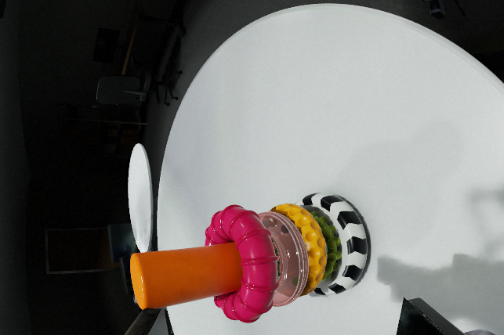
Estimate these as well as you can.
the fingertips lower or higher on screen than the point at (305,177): Lower.
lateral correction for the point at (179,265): Left.
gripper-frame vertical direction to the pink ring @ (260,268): Down.
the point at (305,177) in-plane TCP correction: Right 4.7 centimeters, up 4.0 centimeters.
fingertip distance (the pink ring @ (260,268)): 7.9 centimeters.
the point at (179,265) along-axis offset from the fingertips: 7.4 centimeters.
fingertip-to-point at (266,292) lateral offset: Left 0.3 centimeters.
